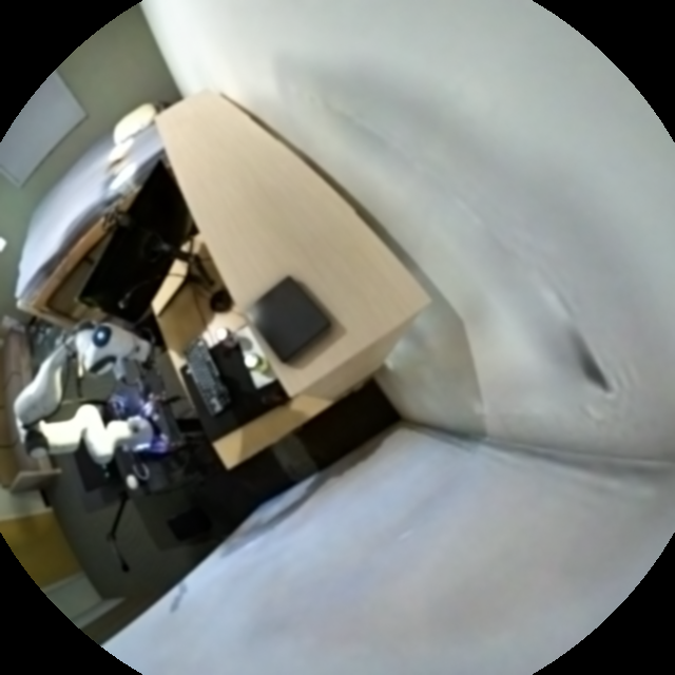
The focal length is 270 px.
Along the camera's viewing axis, the monitor at (x=166, y=206) is 94.4 centimeters out.
Measured across, the dark flat square case at (x=289, y=309) comes to 8.6 centimeters.
Seen from the camera, of the black lamp at (x=227, y=299) and the dark flat square case at (x=289, y=309) the further one is the black lamp.
